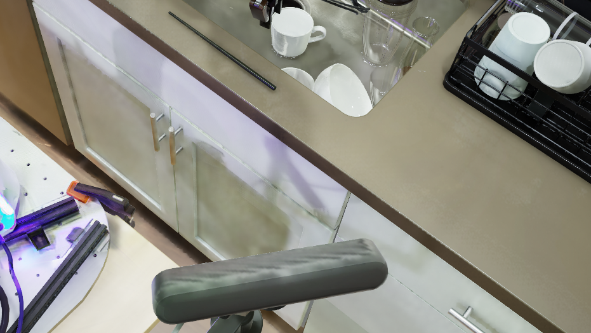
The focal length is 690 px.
Operator: What's the straight distance from the white mug at (297, 20) over to the cabinet door at (122, 143)? Report lengths in millimetres.
Robot: 581 mm
Operator: Quick check: how far is the spot at (151, 180) from the clear blender cup at (395, 21)? Report lengths in millimetres.
Robot: 780 mm
Operator: the white mug at (297, 20) or the white cup at (569, 70) nearer to camera
Robot: the white cup
